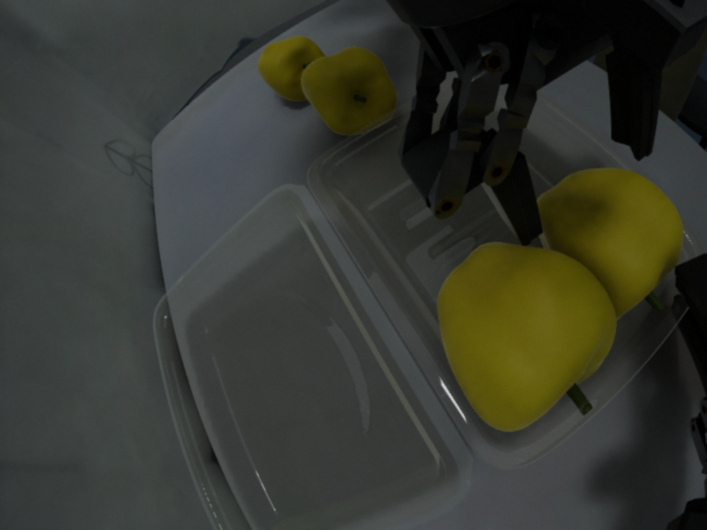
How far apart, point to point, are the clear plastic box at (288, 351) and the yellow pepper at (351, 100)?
19.1 cm
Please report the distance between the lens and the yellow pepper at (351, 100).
21.9 cm
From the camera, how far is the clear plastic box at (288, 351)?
20.2 cm
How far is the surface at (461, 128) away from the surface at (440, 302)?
8.5 cm
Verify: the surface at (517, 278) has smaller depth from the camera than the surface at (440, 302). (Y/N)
Y
